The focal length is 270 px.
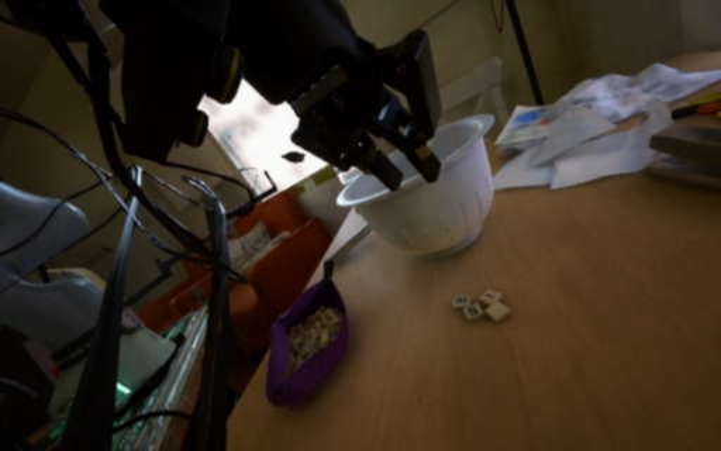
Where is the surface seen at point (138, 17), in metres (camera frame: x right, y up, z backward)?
(-0.056, 0.053, -0.068)

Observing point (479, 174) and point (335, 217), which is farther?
point (335, 217)

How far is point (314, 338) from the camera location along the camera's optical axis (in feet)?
1.248

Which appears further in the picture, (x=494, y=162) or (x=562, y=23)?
(x=562, y=23)

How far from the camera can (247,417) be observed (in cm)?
36.1

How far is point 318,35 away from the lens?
5.64 inches

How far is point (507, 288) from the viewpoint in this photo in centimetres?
31.5

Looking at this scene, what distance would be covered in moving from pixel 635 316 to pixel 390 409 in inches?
9.13

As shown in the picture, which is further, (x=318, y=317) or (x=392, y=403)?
(x=318, y=317)

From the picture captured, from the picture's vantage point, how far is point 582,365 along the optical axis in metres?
0.214

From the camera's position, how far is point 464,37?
4.238 feet

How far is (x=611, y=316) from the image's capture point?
0.764ft

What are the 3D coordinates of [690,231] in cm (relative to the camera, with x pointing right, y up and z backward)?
(32.0, -0.6, -25.8)

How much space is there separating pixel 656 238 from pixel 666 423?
186mm

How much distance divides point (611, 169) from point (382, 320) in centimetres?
40.1

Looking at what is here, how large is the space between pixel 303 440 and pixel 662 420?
301mm

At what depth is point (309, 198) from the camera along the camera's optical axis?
1.835m
